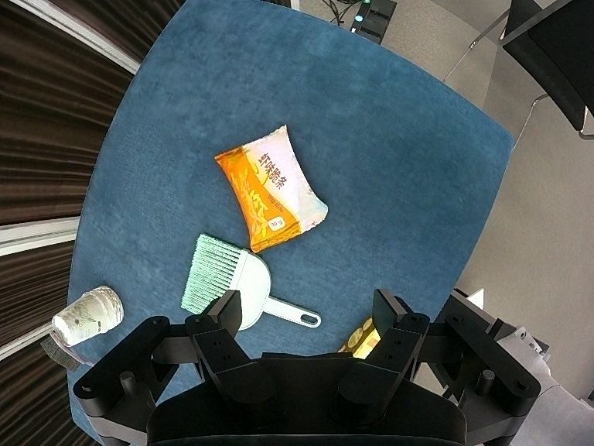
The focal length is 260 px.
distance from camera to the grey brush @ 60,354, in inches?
8.9 in.

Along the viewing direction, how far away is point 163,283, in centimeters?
I'd say 34.1 cm.

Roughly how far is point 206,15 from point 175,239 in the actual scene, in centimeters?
About 34.6 cm apart.

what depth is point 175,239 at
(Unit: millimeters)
Looks like 332 mm.

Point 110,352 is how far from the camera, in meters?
It's about 0.067 m away.

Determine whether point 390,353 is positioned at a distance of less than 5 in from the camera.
yep

